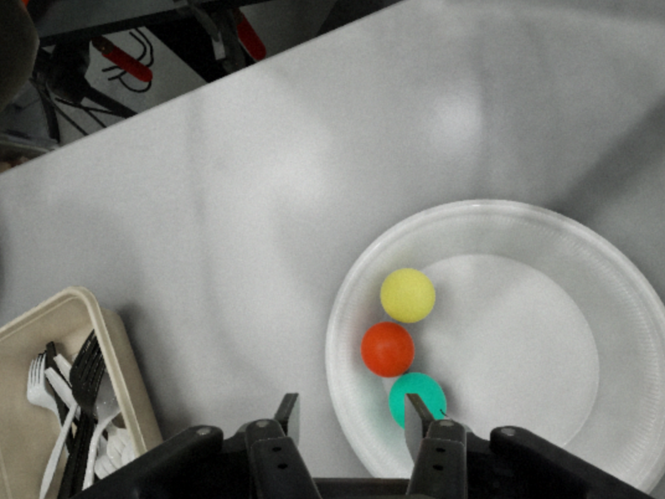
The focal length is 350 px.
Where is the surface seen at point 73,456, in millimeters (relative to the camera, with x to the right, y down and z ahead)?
(-228, 182, 325)

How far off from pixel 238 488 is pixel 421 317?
16.4cm

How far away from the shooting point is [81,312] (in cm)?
33.4

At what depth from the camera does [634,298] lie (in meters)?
0.218

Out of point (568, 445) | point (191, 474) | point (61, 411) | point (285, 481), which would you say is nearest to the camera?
point (285, 481)

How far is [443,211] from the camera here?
254 mm

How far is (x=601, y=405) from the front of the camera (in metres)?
0.234

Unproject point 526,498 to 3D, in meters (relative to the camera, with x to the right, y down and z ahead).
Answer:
(0.060, 0.076, 0.108)

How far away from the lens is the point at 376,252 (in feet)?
0.874

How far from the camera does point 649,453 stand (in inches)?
8.22

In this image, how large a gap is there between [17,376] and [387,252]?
0.372 meters

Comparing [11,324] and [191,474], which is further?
[11,324]

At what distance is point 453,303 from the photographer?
0.888 ft

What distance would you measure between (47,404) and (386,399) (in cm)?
32.3

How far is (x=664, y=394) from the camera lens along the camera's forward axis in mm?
209

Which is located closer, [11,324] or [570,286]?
[570,286]

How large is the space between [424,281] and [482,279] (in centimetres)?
5.2
